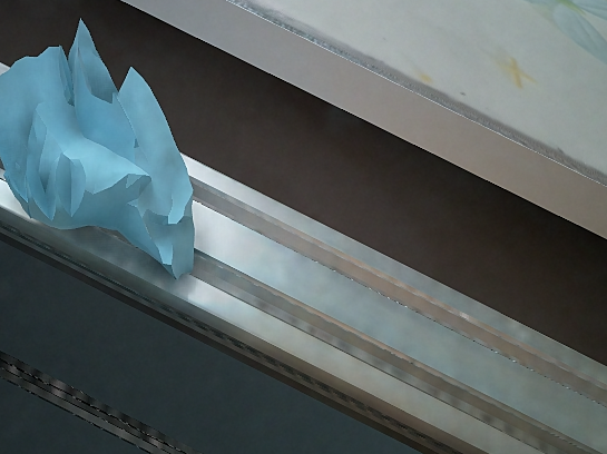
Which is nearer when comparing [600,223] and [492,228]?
[600,223]

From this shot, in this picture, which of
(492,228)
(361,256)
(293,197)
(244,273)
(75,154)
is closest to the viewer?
(75,154)

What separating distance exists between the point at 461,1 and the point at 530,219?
13.6 centimetres

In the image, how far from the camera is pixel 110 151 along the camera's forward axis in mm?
122

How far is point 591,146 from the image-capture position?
0.166 m

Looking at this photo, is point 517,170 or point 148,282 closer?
point 148,282

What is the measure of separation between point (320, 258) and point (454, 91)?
82 millimetres

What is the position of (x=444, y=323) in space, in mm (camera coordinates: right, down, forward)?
(59, 41, 171)

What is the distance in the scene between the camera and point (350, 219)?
0.215 m

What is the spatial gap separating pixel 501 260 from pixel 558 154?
93mm

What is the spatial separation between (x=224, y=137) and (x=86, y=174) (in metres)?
0.120

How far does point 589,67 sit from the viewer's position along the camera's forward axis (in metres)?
0.214

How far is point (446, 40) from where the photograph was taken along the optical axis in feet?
0.598

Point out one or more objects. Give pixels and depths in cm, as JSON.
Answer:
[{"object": "light blue paper scrap", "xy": [99, 151], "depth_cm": 12.0}]

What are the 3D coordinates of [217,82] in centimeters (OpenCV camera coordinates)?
(-5.4, -8.8, 24.7)

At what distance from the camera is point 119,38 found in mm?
243

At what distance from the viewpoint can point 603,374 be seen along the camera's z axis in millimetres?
171

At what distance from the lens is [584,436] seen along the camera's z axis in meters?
0.150
